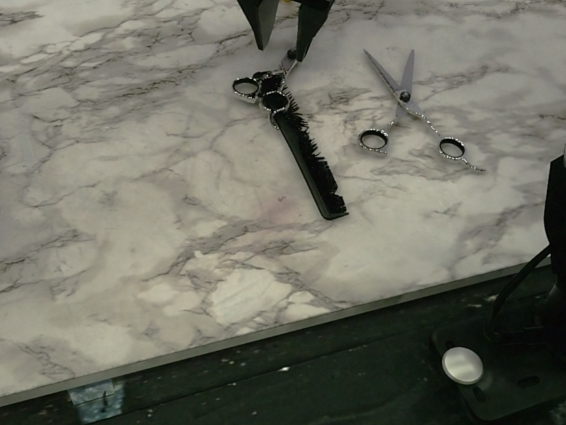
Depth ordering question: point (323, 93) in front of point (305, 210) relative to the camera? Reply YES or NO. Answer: NO
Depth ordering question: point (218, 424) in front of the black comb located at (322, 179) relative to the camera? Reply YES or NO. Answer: YES
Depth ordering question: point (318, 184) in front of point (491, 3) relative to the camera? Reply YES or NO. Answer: YES
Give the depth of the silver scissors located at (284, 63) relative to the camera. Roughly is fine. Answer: 27 inches
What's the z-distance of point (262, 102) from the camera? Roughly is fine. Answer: 26 inches
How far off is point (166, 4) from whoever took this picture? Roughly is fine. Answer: 29 inches
